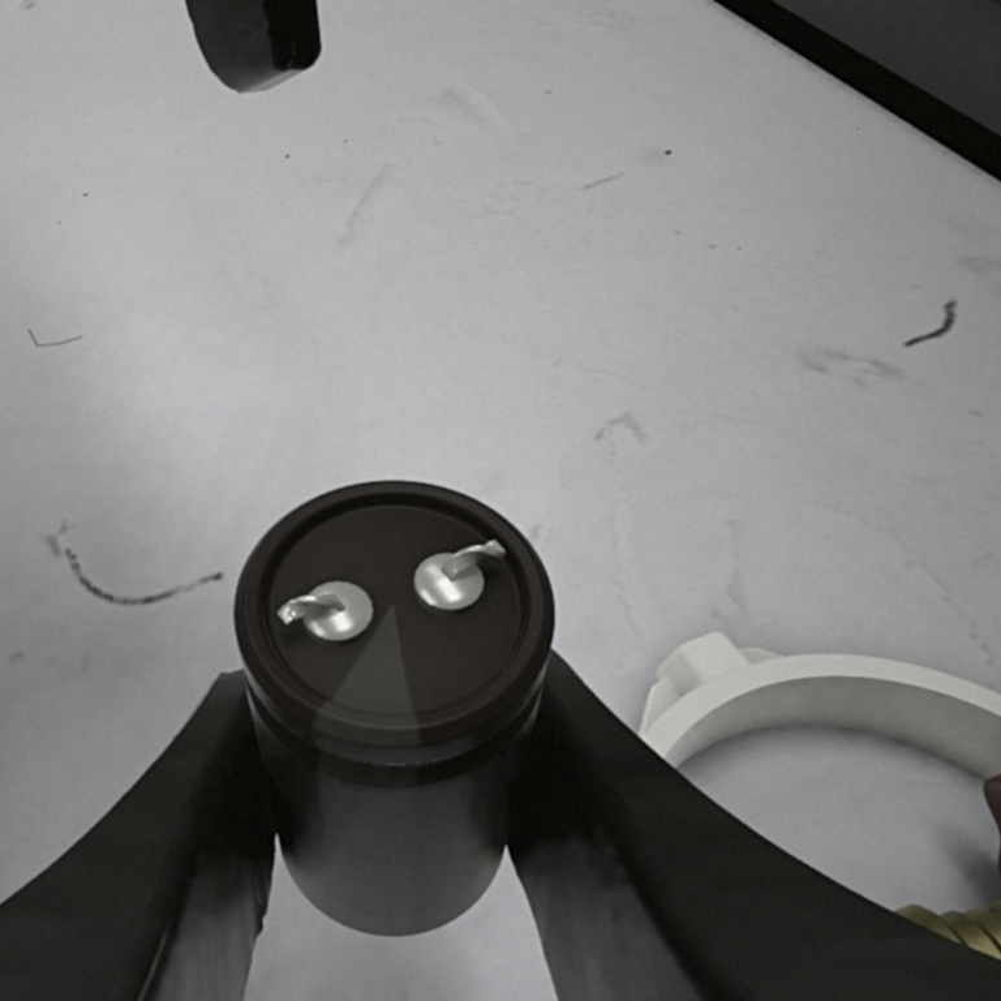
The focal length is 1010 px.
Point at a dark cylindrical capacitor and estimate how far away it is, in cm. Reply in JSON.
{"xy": [408, 757], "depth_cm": 8.1}
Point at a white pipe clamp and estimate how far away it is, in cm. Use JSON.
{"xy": [737, 692], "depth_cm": 20.7}
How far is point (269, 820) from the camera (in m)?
0.116
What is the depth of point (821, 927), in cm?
6.7
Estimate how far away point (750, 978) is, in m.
0.060
